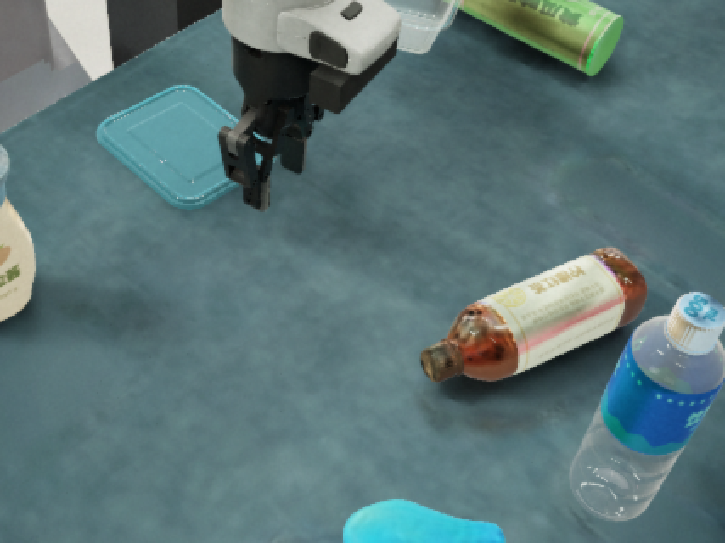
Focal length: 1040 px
Question: Which of the cream sauce bottle at (x=2, y=265) and the point at (x=590, y=51) is at the front, depth-wise?
Answer: The cream sauce bottle at (x=2, y=265)

Question: which one is more distant the lid at (x=191, y=180) or the brown bottle at (x=549, y=304)
Answer: The lid

Question: What is the distance between the camera and the clear water bottle at (x=637, y=442)?
Answer: 66.7 cm

Question: Give the depth of the point at (x=177, y=58) relative to the camera.
Answer: 106.1 cm

